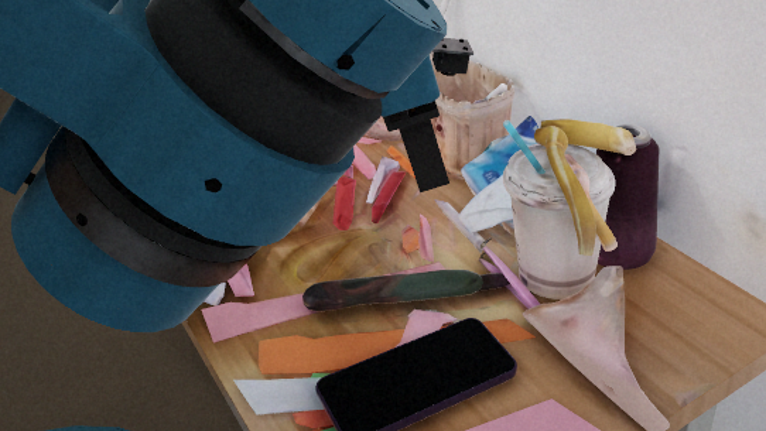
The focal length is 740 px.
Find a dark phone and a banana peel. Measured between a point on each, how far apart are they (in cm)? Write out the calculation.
Dark phone: at (351, 397), depth ~ 55.2 cm
Banana peel: at (556, 147), depth ~ 57.6 cm
Difference across the image ~ 24.6 cm
Depth difference = 57.6 - 55.2 = 2.4 cm
Straight-line distance = sqrt(difference across the image**2 + depth difference**2) = sqrt(24.6**2 + 2.4**2) = 24.7 cm
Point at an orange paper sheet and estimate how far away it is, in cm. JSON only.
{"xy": [303, 359], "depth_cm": 60.2}
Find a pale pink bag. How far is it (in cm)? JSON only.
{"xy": [598, 341], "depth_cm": 56.9}
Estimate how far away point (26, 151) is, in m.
0.243
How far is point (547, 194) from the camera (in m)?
0.583
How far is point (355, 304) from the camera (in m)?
0.642
